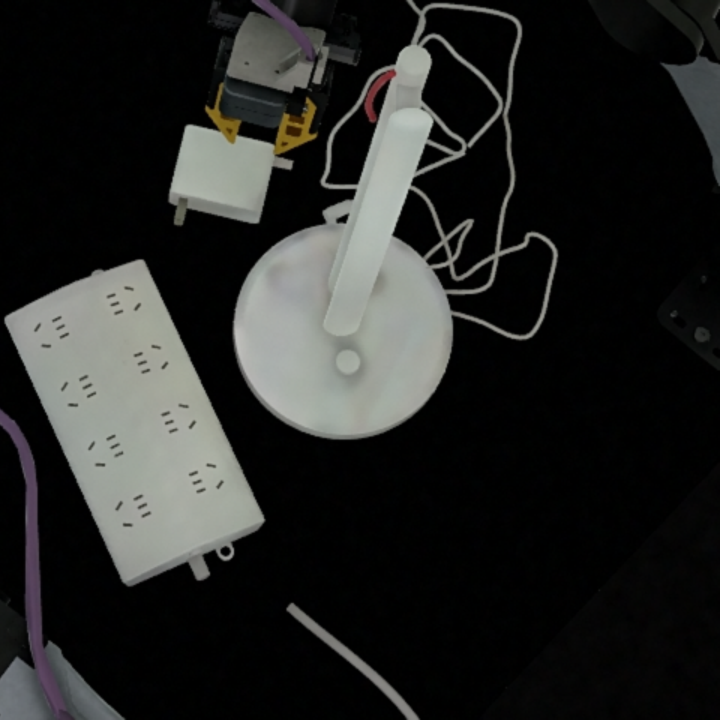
Where along the depth axis is the white plug adapter seen at [210, 156], counting from the camera in m? Leave out the unit. -> 2.07
Let's figure out how wide the white power strip seen at [170, 443] is. Answer in m. Leave out the unit. -> 0.10
What is the length of the white power strip seen at [170, 443] at its widest or tallest, whichever is longer in m? Leave out the unit. -> 0.22
